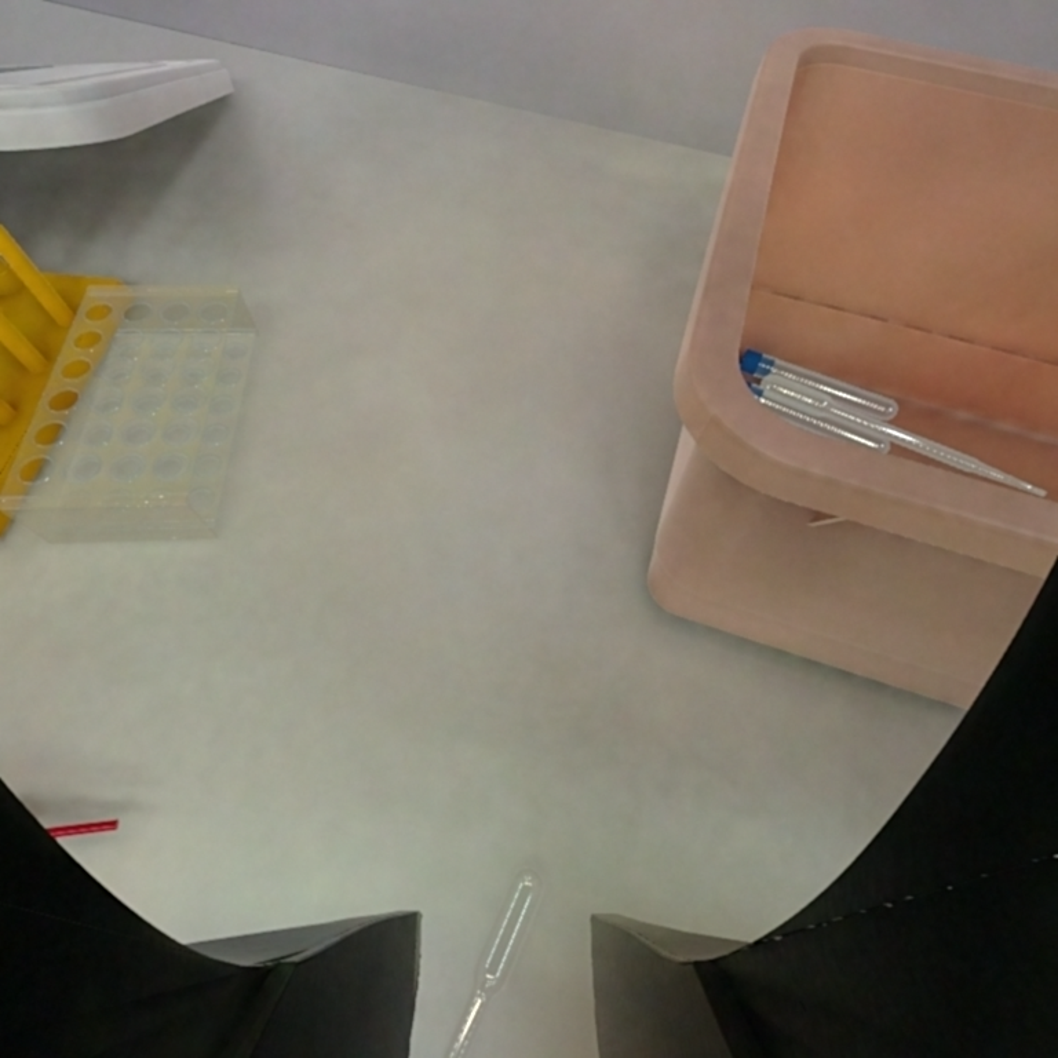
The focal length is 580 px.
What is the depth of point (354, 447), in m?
0.294
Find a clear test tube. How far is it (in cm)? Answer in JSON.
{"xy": [880, 409], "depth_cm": 30.7}
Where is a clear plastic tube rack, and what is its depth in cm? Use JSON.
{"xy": [153, 321], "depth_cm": 28.3}
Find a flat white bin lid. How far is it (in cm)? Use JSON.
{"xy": [70, 113], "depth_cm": 22.2}
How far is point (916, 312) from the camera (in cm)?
28.8
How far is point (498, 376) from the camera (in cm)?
32.2
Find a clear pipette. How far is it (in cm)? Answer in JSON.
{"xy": [504, 936], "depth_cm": 19.1}
